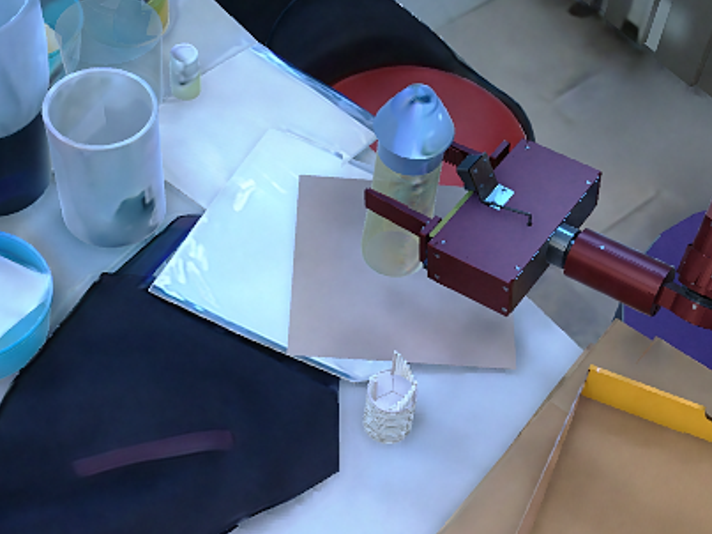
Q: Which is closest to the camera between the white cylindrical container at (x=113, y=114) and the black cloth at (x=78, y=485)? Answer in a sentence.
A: Checking the white cylindrical container at (x=113, y=114) against the black cloth at (x=78, y=485), the one with less depth is the black cloth.
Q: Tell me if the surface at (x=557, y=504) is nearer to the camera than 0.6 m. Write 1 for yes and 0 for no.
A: 0
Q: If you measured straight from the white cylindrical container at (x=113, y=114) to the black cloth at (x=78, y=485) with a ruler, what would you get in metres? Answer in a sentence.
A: The actual distance between the white cylindrical container at (x=113, y=114) and the black cloth at (x=78, y=485) is close to 0.373 m.
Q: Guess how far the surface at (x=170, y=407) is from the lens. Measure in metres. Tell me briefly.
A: The depth of the surface at (x=170, y=407) is 1.130 m.
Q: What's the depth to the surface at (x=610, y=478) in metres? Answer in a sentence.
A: Relative to the camera, the surface at (x=610, y=478) sits at a depth of 1.129 m.
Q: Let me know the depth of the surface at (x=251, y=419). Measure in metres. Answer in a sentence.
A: The distance between the lens and the surface at (x=251, y=419) is 1.137 m.
